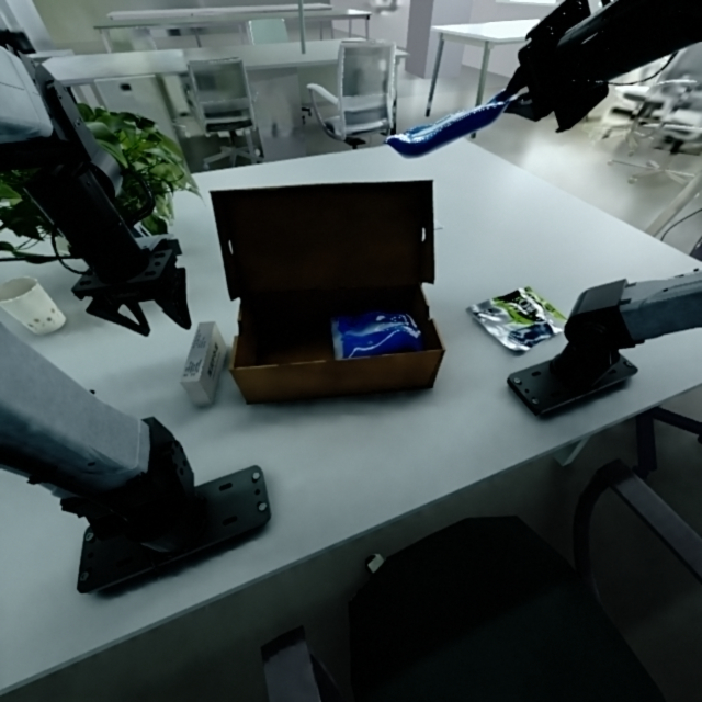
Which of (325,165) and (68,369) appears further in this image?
(325,165)

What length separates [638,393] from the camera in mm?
500

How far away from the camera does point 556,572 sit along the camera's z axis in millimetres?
631

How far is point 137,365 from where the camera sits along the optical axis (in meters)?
0.55

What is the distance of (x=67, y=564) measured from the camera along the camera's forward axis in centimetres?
36.3

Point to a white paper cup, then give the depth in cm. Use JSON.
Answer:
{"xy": [30, 307], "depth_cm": 55.8}

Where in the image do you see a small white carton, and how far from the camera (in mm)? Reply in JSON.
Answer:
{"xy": [197, 370], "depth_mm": 460}

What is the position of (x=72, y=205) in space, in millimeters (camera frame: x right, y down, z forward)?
(-261, -137, 305)

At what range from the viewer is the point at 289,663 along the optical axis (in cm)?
40.5

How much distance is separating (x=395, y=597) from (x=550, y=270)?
73.7 centimetres

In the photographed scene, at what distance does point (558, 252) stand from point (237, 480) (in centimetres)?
81.6

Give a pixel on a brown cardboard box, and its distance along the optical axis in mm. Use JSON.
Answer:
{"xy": [294, 282], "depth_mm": 522}

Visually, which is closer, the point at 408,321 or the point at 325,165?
the point at 408,321

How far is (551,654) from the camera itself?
0.55 metres

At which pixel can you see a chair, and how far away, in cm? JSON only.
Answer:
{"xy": [436, 637], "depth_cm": 56.5}

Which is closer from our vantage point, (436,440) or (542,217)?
(436,440)

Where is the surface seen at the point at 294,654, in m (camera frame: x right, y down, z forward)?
(-0.071, 0.383, 0.410)

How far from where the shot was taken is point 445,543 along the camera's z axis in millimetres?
672

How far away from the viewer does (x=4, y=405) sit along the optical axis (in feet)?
0.54

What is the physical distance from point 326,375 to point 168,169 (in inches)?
21.54

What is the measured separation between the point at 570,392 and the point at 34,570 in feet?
2.33
